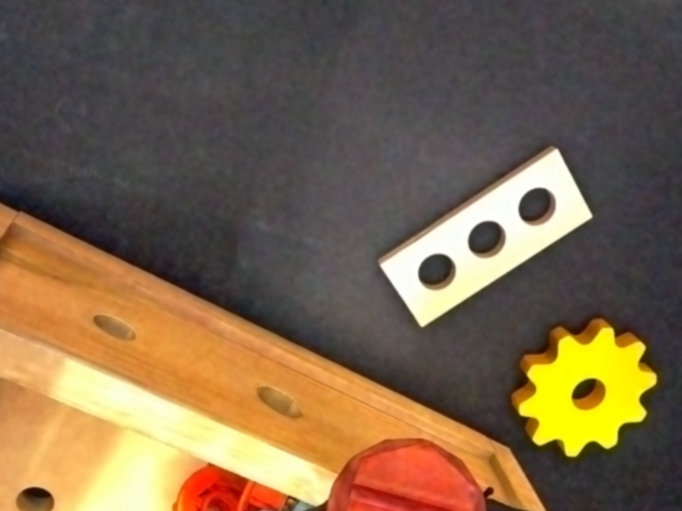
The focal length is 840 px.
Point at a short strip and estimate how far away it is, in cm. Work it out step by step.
Location: (446, 297)
Edges: (399, 293), (574, 180)
Apparent size = sqrt((574 - 399)**2 + (293 - 180)**2) = 208 px
Physical size ~ 7.0 cm
Depth = focal length * physical size / apparent size = 840 * 7.0 / 208 = 28.3 cm
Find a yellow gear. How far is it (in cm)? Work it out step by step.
Location: (564, 371)
Edges: (529, 435), (637, 339)
Apparent size = sqrt((637 - 529)**2 + (435 - 339)**2) = 144 px
Physical size ~ 5.4 cm
Depth = focal length * physical size / apparent size = 840 * 5.4 / 144 = 31.5 cm
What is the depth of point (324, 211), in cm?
27.9
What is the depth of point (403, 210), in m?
0.283
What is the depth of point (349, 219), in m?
0.281
